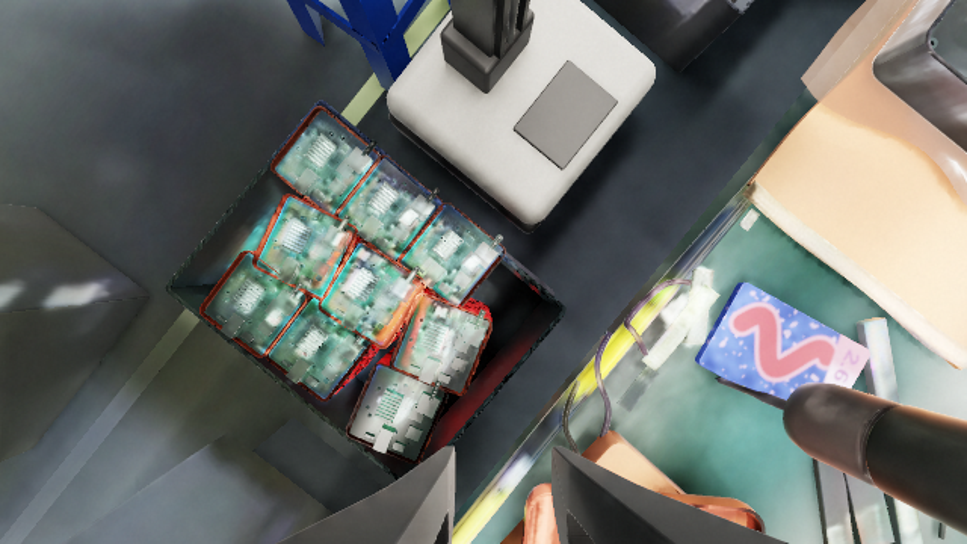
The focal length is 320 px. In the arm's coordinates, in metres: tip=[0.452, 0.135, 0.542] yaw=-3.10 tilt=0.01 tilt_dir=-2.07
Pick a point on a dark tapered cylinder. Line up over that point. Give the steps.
Dark tapered cylinder: pixel (917, 476)
Spot straight below the gripper: (483, 286)
Error right in the picture ≈ 0.135 m
Error up in the picture ≈ -0.015 m
Picture right, in the arm's axes = (cos(yaw), sin(yaw)) = (cos(-3.10), sin(-3.10)) = (-0.999, -0.042)
Picture up, in the arm's axes = (-sin(yaw), cos(yaw)) = (0.042, -0.999)
Move = error right × picture right + error up × picture up = 0.135 × (-0.999, -0.042) + (-0.015) × (0.042, -0.999) = (-0.135, 0.009) m
Target = tip + move = (0.452, 0.135) + (-0.135, 0.009) = (0.317, 0.144) m
Length of the move = √((-0.135)² + 0.009²) = 0.135 m
Lined up already (within 0.02 m)? 0.135 ≥ 0.02, so no
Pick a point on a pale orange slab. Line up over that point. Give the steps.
Pale orange slab: pixel (908, 242)
Spot straight below the gripper: (483, 286)
Error right in the picture ≈ 0.247 m
Error up in the picture ≈ 0.066 m
Picture right, in the arm's axes = (cos(yaw), sin(yaw)) = (cos(-3.10), sin(-3.10)) = (-0.999, -0.042)
Picture up, in the arm's axes = (-sin(yaw), cos(yaw)) = (0.042, -0.999)
Move = error right × picture right + error up × picture up = 0.247 × (-0.999, -0.042) + 0.066 × (0.042, -0.999) = (-0.244, -0.076) m
Target = tip + move = (0.452, 0.135) + (-0.244, -0.076) = (0.208, 0.059) m
Length of the move = √((-0.244)² + (-0.076)²) = 0.256 m
Lined up already (within 0.02 m)? 0.256 ≥ 0.02, so no
